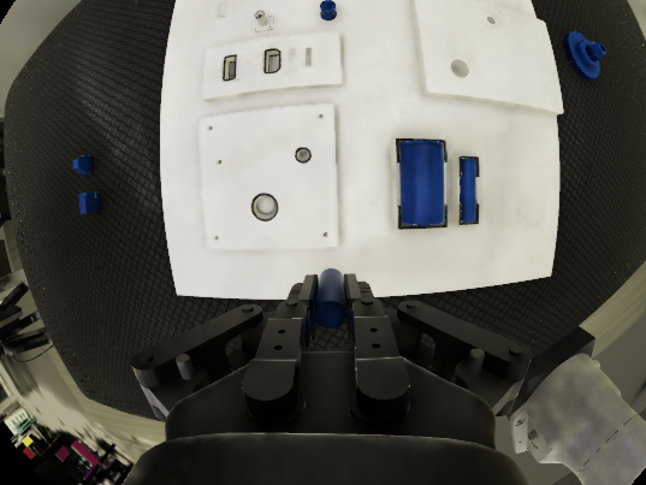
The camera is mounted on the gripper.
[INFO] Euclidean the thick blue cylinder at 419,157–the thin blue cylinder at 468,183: 5.3 cm.
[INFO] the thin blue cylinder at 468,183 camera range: 18.5 cm.
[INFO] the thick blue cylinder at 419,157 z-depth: 16.7 cm.
